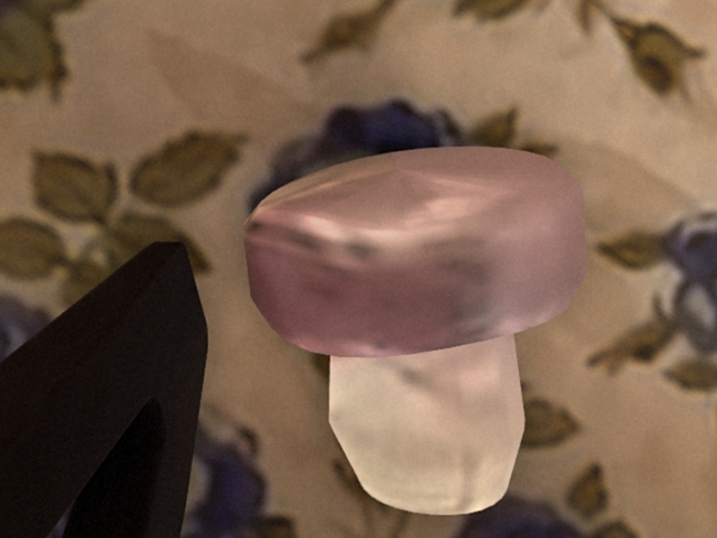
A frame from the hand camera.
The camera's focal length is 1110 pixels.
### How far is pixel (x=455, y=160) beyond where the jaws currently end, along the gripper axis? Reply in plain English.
For the fingertips to be even with pixel (x=455, y=160), the arm must advance 16 millimeters.

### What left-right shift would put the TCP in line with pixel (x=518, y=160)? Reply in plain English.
The off-center distance of pixel (x=518, y=160) from the gripper centerline is 5 millimeters right.

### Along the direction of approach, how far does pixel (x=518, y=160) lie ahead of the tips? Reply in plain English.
Looking down the gripper's axis, the fingertips are behind pixel (x=518, y=160) by 16 millimeters.

